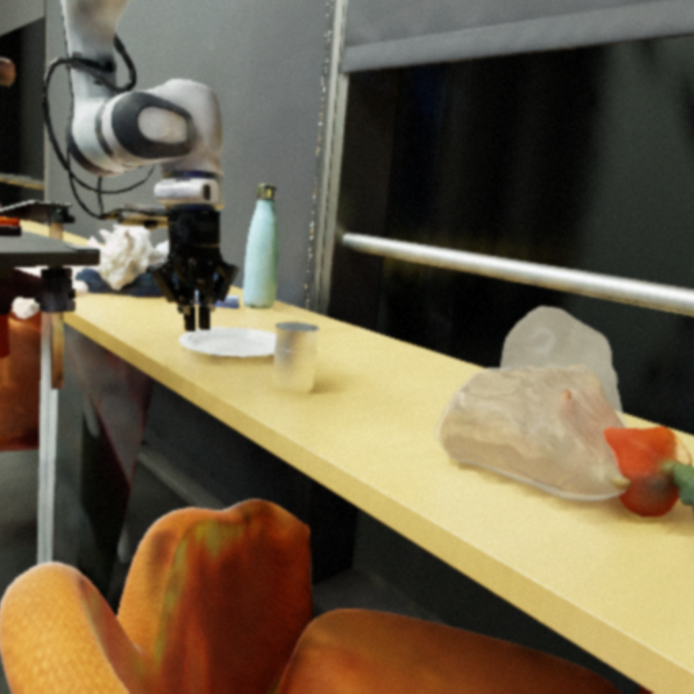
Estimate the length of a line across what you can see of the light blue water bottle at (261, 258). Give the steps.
True size ≈ 23.0 cm
Edge pixels: (257, 308), (266, 200)
Apparent size = √((266 − 257)² + (308 − 200)²) = 108 px
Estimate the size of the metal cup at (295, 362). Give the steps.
True size ≈ 9.9 cm
Edge pixels: (293, 393), (298, 321)
Apparent size = √((298 − 293)² + (393 − 321)²) = 72 px
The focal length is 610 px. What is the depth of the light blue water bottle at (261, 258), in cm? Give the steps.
Depth = focal length × true size / apparent size = 610 × 23.0 / 108 = 129.9 cm
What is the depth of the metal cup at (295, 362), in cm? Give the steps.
Depth = focal length × true size / apparent size = 610 × 9.9 / 72 = 83.9 cm
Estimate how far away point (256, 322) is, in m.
1.191
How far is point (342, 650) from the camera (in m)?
0.765
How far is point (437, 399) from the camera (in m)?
0.833
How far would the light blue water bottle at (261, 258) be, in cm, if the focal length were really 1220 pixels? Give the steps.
Depth = focal length × true size / apparent size = 1220 × 23.0 / 108 = 259.8 cm
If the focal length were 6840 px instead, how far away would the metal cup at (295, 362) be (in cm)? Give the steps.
Depth = focal length × true size / apparent size = 6840 × 9.9 / 72 = 940.5 cm
